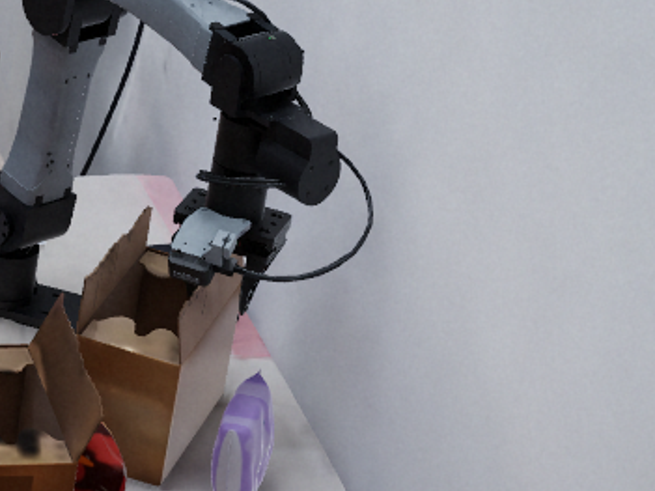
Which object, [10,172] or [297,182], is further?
[10,172]

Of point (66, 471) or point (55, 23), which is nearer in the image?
point (66, 471)

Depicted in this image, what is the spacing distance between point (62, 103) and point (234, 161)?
0.846 ft

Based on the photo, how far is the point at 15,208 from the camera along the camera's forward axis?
10.157 feet

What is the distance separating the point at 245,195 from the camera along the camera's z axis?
9.421ft

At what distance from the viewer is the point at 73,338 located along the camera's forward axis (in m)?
2.794

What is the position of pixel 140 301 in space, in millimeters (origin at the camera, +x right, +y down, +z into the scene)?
(-191, 57, 3102)

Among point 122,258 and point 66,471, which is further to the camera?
point 122,258

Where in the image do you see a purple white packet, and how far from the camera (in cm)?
(239, 445), 286.2 cm

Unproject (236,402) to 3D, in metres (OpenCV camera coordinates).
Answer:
(-0.088, 0.151, 2.910)

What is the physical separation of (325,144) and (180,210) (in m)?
0.177

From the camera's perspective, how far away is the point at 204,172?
9.346 ft

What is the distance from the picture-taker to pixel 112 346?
2.894 metres

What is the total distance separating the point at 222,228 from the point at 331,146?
13.4 cm

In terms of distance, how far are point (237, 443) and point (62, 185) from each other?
1.298 ft

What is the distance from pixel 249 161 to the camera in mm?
2856

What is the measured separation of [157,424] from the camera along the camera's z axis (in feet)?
9.568

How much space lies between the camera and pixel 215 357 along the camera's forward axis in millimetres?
3028
